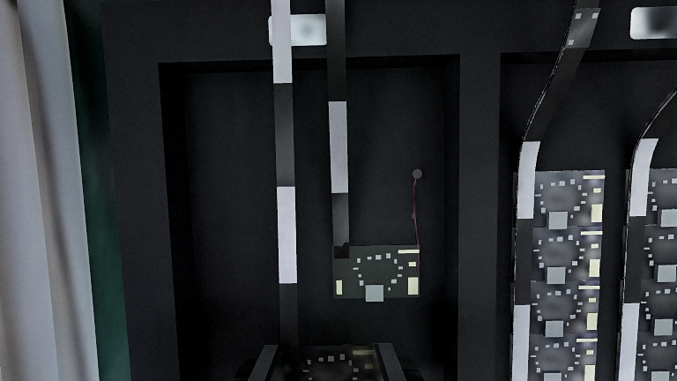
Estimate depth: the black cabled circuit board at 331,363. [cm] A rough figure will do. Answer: around 15 cm
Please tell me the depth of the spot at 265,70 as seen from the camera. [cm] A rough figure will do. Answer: around 15 cm
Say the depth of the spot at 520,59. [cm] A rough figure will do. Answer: around 15 cm
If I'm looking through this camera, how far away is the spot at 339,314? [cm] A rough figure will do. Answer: around 17 cm
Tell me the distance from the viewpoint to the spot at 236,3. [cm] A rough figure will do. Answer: around 13 cm
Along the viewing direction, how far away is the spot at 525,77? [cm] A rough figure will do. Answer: around 16 cm
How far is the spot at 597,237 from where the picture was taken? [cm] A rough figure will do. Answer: around 16 cm
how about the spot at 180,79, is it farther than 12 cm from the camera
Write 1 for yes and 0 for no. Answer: 1
